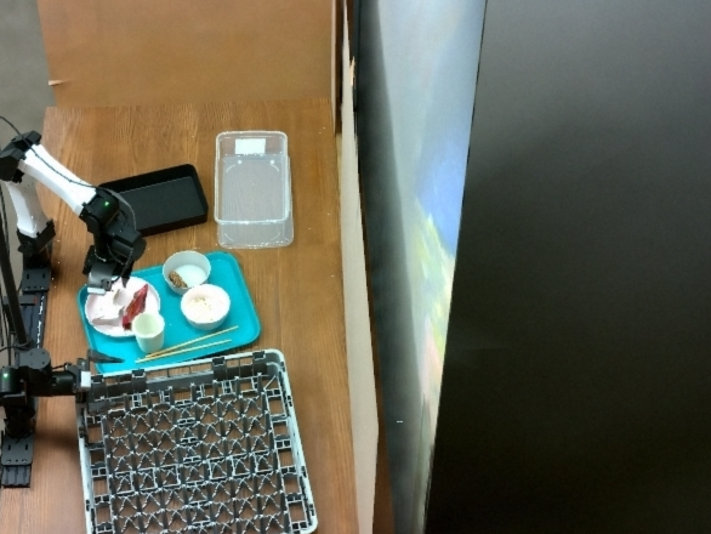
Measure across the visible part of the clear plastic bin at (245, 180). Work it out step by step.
Physical size ≈ 19.0 cm
Opposite edges: (214, 187), (288, 187)
Size in the image = 288 − 214 = 74 px
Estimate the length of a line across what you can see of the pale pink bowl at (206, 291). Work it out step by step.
Physical size ≈ 11.9 cm
Opposite edges: (196, 286), (217, 327)
Size in the image = √((217 − 196)² + (327 − 286)²) = 46 px
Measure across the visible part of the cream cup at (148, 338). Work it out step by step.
Physical size ≈ 9.9 cm
Opposite edges: (148, 312), (148, 353)
Size in the image = 353 − 312 = 41 px
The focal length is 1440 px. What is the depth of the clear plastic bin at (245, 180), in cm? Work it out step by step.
Distance from the camera = focal length × physical size ÷ size in the image = 1440 × 19.0 ÷ 74 = 369.7 cm
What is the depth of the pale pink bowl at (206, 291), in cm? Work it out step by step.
Distance from the camera = focal length × physical size ÷ size in the image = 1440 × 11.9 ÷ 46 = 372.5 cm
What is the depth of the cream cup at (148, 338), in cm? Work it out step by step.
Distance from the camera = focal length × physical size ÷ size in the image = 1440 × 9.9 ÷ 41 = 347.7 cm
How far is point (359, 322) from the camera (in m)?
2.876
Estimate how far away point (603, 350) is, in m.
2.166
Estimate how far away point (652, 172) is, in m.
1.855
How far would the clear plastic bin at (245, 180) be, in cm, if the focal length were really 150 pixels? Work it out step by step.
Distance from the camera = focal length × physical size ÷ size in the image = 150 × 19.0 ÷ 74 = 38.5 cm
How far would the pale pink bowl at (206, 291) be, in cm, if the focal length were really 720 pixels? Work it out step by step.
Distance from the camera = focal length × physical size ÷ size in the image = 720 × 11.9 ÷ 46 = 186.3 cm
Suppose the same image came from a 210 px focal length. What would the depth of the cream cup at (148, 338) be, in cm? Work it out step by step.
Distance from the camera = focal length × physical size ÷ size in the image = 210 × 9.9 ÷ 41 = 50.7 cm
